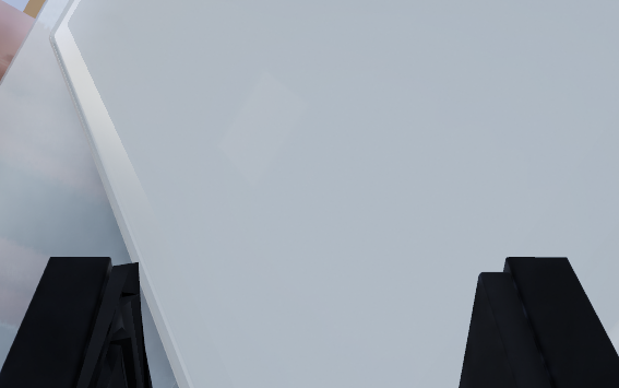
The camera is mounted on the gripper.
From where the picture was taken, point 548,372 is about 73 millimetres away.
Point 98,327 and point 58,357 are 5 millimetres apart.
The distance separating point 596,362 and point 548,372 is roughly 5 millimetres.
